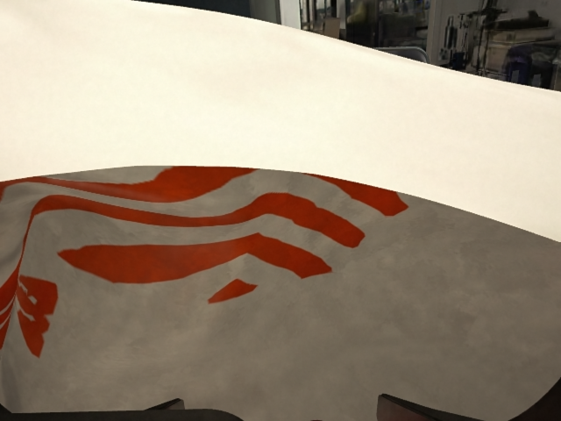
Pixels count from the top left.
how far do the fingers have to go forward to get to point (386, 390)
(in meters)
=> 0.077 m
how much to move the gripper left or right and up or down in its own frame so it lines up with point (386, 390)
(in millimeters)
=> right 69 mm, down 79 mm
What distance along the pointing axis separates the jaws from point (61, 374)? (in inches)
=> 1.9 in
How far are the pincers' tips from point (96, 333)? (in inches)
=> 3.7 in
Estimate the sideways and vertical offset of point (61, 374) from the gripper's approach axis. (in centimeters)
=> left 11.5 cm, down 3.2 cm
